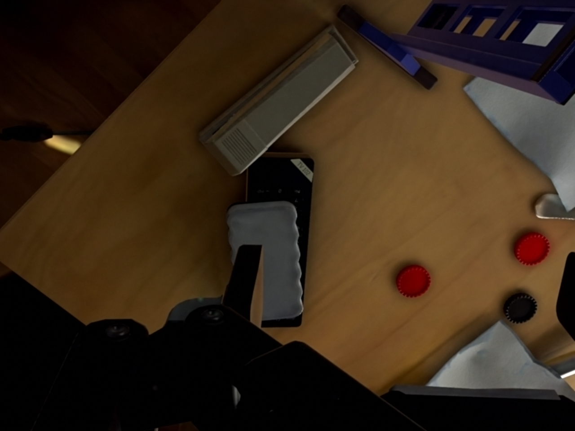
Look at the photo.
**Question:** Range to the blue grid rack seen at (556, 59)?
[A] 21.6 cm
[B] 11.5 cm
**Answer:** A

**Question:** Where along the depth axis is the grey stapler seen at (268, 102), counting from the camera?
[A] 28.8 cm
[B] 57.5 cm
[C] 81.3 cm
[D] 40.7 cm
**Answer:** D

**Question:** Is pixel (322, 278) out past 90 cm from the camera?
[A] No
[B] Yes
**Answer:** A

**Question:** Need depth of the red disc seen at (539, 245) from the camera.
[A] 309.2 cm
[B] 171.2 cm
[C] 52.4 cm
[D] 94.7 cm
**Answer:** C

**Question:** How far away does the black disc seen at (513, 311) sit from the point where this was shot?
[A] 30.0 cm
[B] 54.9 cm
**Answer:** B

